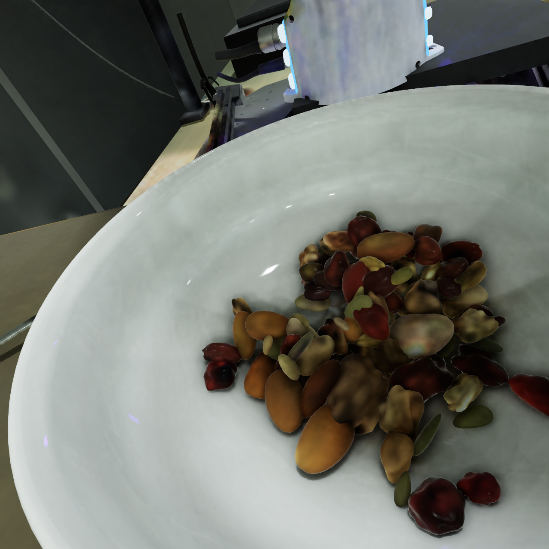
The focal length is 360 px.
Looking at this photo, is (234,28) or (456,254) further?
(234,28)

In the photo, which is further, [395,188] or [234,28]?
[234,28]

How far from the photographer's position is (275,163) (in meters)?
0.16

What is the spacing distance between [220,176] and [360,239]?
0.07 m

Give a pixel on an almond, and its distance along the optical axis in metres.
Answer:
(287, 391), 0.113 metres

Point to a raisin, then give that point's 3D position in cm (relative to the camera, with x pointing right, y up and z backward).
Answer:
[464, 256], at (6.7, 0.6, -12.5)

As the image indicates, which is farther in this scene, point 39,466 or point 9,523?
point 9,523

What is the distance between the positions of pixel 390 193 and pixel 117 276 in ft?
0.38

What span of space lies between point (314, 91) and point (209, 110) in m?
0.40

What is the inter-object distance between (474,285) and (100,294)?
0.12 metres

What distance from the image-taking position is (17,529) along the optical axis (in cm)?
13.1

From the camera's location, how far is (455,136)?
131 mm

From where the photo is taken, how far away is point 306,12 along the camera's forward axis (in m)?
0.36

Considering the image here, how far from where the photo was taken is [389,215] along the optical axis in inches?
6.18

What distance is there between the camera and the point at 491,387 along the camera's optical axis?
0.332 ft

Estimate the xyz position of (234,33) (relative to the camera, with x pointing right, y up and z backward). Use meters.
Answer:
(-0.090, 0.539, -0.796)

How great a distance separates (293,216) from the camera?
0.557 feet

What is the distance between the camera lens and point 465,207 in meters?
0.14

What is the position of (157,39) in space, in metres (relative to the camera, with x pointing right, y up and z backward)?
(-0.206, 0.413, -0.626)
